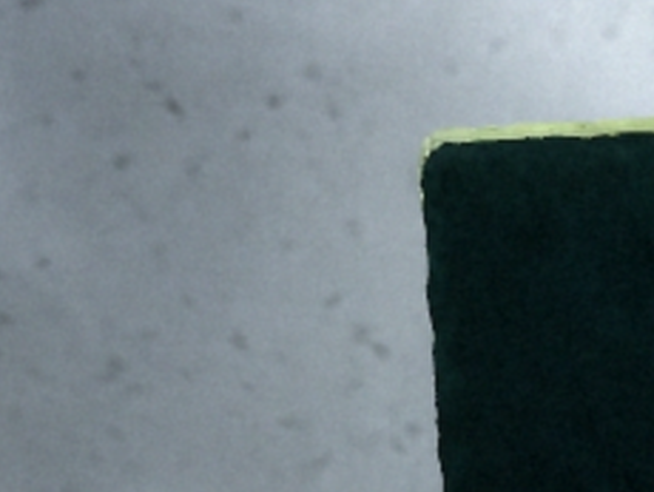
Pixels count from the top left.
The spot at (317,15) to the spot at (38,154), how far?
(a) 0.046 m
(b) 0.085 m
Answer: a
Is the spot at (317,15) farther from the camera than the spot at (615,282), or is it the other way around?
(a) the spot at (317,15)
(b) the spot at (615,282)
Answer: a
Estimate the real-world distance between the spot at (615,282) and the spot at (95,228).
(a) 0.264 m
(b) 0.119 m
(c) 0.178 m
Answer: b
